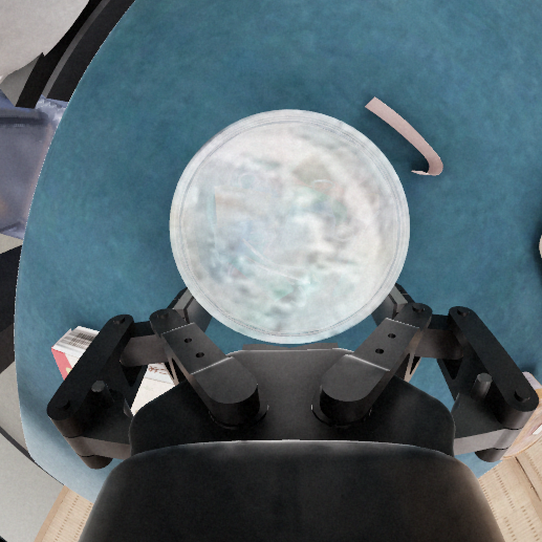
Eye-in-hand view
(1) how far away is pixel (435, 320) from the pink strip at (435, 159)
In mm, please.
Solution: Looks like 101 millimetres.
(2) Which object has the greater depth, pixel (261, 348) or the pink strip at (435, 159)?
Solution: The pink strip at (435, 159) is further away.
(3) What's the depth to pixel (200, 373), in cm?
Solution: About 6.5 centimetres from the camera.
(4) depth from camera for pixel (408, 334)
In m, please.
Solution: 0.077 metres.
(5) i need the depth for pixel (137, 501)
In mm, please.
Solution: 23 millimetres, roughly.
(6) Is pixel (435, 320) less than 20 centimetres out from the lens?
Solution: Yes.
